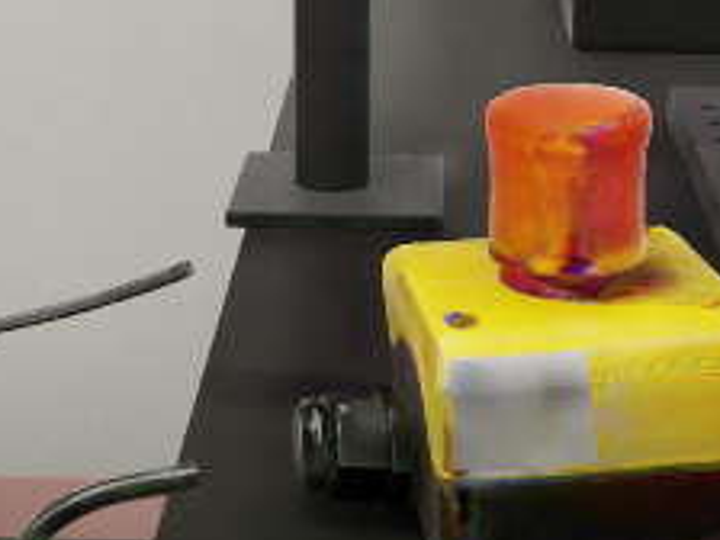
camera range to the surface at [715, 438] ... 0.462 m.
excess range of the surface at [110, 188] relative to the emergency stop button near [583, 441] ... 1.781 m.
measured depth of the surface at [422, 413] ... 0.476 m.
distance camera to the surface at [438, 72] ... 0.950 m.
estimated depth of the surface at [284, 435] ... 0.547 m.
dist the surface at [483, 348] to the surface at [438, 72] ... 0.506 m.
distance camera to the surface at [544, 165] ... 0.459 m.
